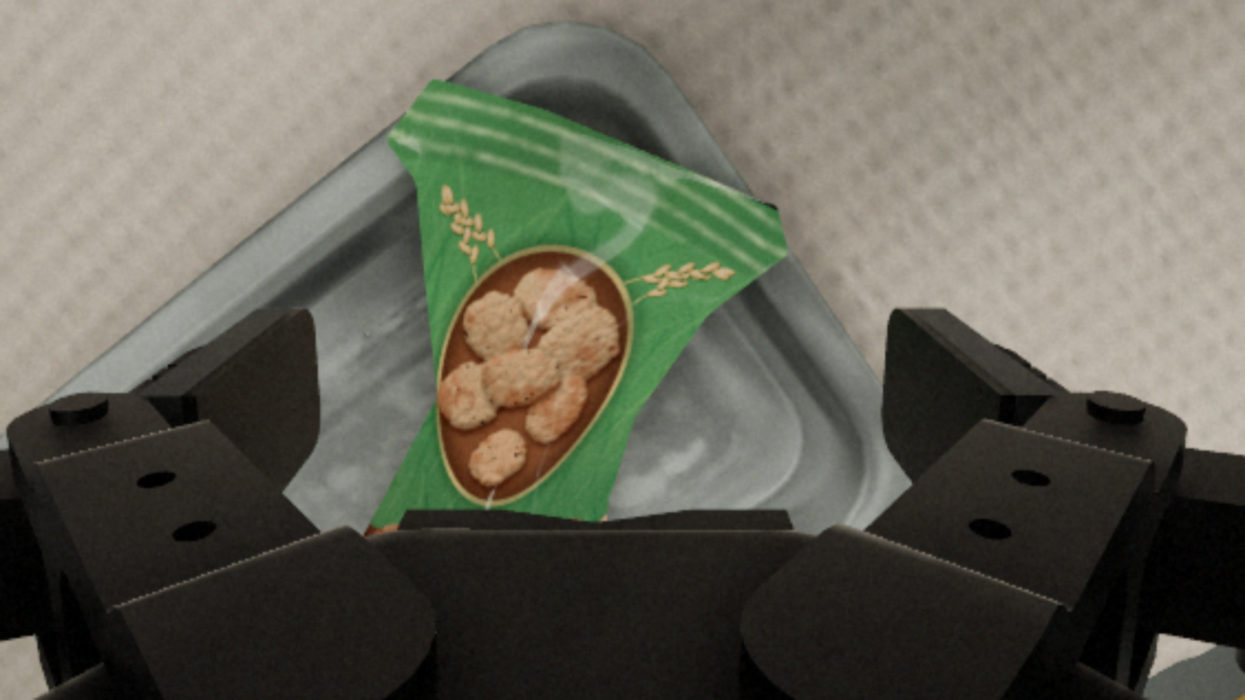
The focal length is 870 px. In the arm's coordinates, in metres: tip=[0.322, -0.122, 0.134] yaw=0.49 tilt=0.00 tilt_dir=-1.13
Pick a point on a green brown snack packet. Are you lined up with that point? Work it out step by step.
Green brown snack packet: at (597, 310)
Going straight down, the gripper lands at: (603, 226)
Offset right in the image ~ -0.002 m
Offset up in the image ~ -0.023 m
Image right, in the arm's axes = (cos(yaw), sin(yaw)) = (cos(0.49), sin(0.49)) = (0.882, 0.471)
Image up, in the arm's axes = (-sin(yaw), cos(yaw)) = (-0.471, 0.882)
Move = offset right * image right + offset up * image up = -0.002 * (0.882, 0.471) + (-0.023) * (-0.471, 0.882) = (0.009, -0.021) m
Goal = tip + move = (0.322, -0.122) + (0.009, -0.021) = (0.331, -0.143) m
Length of the move = sqrt(0.009**2 + (-0.021)**2) = 0.023 m
Lined up (within 0.02 m)? 0.023 >= 0.02, so no
